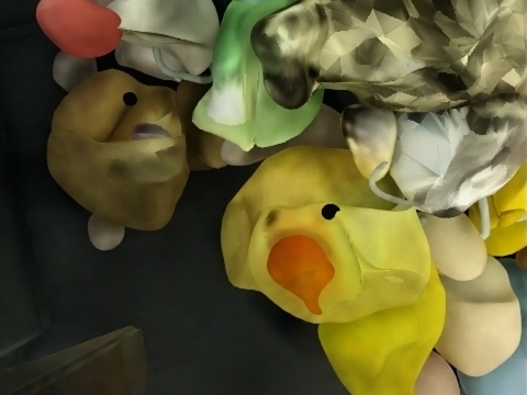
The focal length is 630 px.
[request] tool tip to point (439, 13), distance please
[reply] 0.065 meters.
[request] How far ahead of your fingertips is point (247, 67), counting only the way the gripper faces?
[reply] 0.064 meters.
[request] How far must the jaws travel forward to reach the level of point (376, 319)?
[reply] 0.022 meters.
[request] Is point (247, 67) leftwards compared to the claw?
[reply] Yes.
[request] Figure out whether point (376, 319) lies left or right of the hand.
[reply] Right.
